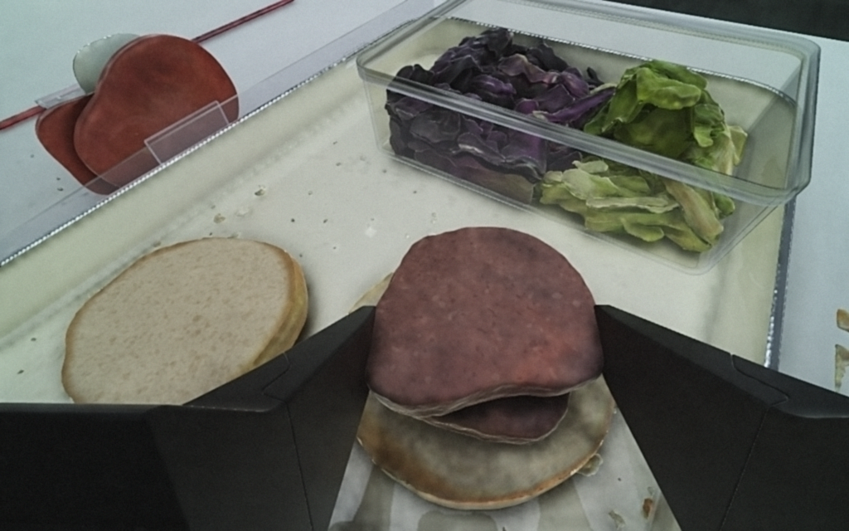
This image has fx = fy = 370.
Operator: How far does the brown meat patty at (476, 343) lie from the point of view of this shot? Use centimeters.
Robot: 9.6 centimeters
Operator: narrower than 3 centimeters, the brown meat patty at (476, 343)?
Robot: no
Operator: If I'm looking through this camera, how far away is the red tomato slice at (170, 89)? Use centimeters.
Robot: 18.4 centimeters
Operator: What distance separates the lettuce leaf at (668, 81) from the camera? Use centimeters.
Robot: 15.9 centimeters
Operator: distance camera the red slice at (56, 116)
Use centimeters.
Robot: 16.6 centimeters
